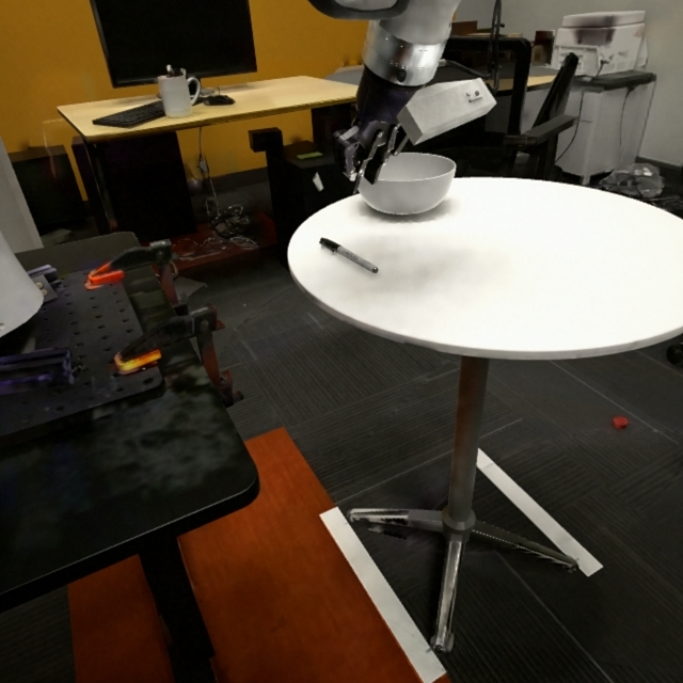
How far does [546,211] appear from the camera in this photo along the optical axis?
2.812 feet

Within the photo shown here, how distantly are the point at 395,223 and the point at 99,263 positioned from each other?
1.475ft

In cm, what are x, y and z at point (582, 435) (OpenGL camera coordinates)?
(66.3, -26.0, -144.2)

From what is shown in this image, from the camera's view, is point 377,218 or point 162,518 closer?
point 162,518

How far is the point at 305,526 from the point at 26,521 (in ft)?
3.041

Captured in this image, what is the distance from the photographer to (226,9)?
2.090 meters

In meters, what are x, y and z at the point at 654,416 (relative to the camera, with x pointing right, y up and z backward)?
(0.893, -0.215, -1.492)

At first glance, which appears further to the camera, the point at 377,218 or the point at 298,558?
the point at 298,558

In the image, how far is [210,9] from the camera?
6.763 feet

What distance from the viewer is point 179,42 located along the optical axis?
80.98 inches

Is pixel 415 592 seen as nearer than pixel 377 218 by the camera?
No

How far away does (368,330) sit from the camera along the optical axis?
0.599 meters

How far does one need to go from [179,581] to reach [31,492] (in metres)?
0.472

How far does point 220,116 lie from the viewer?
1.717 meters

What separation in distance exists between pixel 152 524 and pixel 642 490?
1283mm

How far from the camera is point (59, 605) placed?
1.101 m

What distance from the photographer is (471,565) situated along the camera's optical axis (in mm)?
1135

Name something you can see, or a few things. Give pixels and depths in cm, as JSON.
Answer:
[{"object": "desk chair", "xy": [550, 105], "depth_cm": 207.3}, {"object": "white mug", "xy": [176, 96], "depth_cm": 168.5}, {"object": "keyboard", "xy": [126, 117], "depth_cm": 169.0}]
